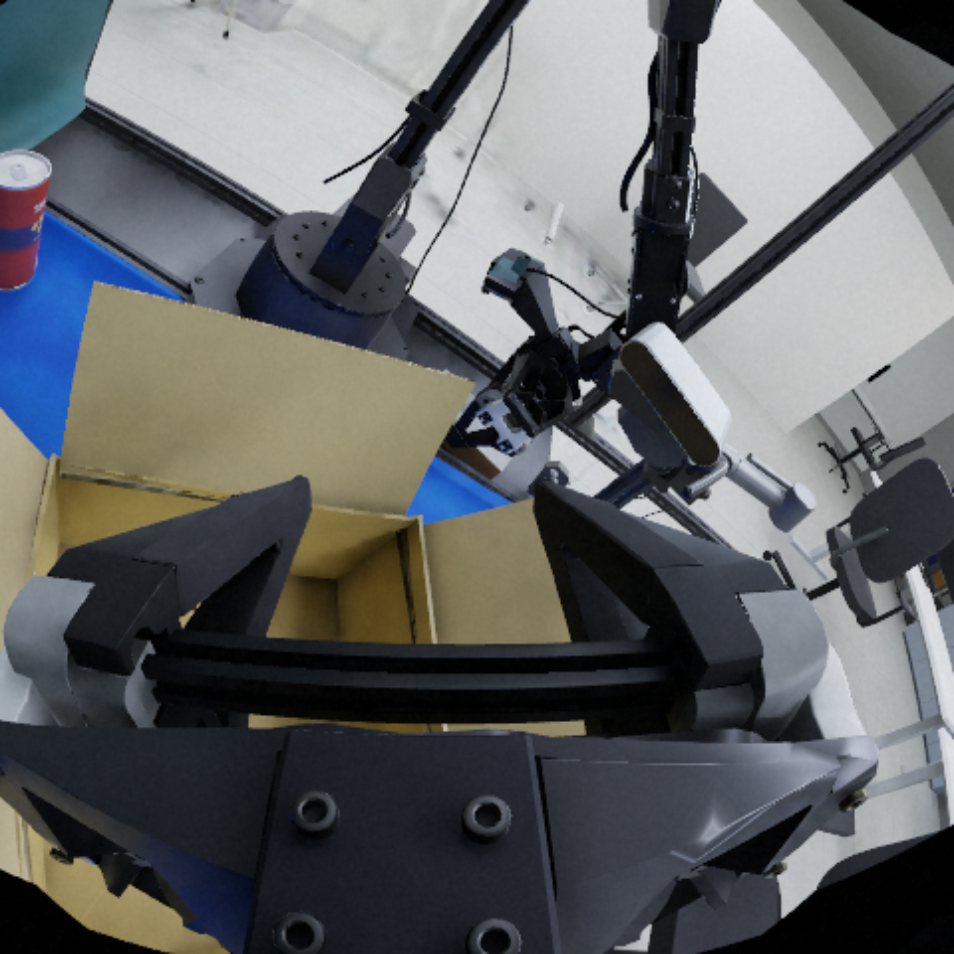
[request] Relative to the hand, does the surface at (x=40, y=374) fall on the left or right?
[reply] left
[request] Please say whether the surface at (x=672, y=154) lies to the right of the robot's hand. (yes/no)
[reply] Yes
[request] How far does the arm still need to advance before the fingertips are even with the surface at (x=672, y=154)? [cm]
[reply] About 24.9 cm.
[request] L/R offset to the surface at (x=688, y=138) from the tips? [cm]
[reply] Probably 17.0 cm to the right.
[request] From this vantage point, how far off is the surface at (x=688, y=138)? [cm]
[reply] It's roughly 30.3 cm from the lens.
